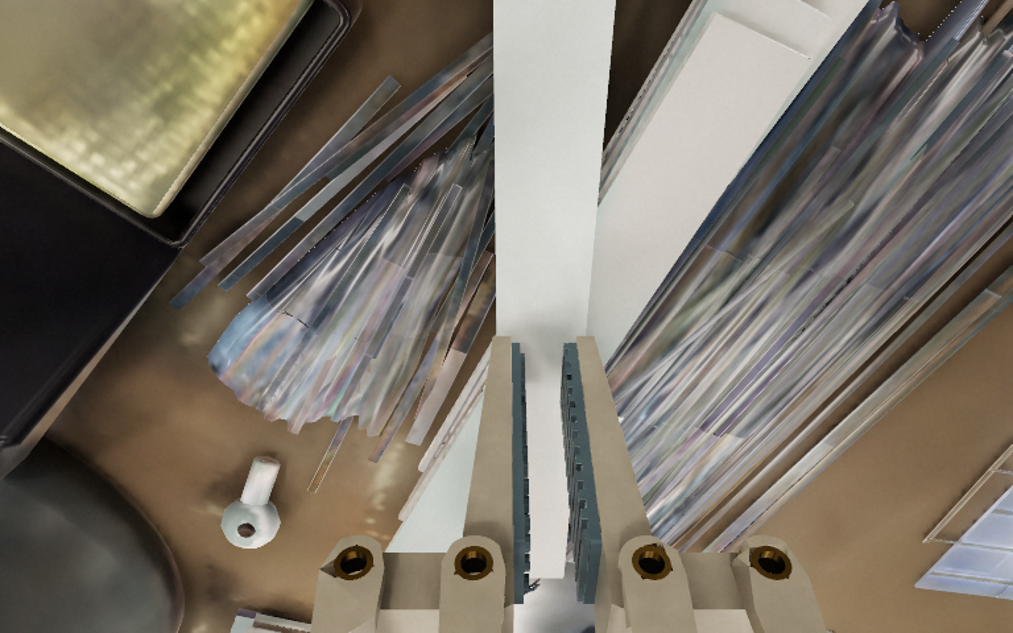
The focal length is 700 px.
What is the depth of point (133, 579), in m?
0.219
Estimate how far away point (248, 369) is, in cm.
18.4
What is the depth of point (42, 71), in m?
0.129
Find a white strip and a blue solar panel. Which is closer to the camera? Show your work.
White strip: pixel (747, 75), depth ≈ 13.1 cm
Blue solar panel: pixel (955, 570), depth ≈ 24.7 cm
Comparison: 13.1 < 24.7
Closer to the camera: white strip
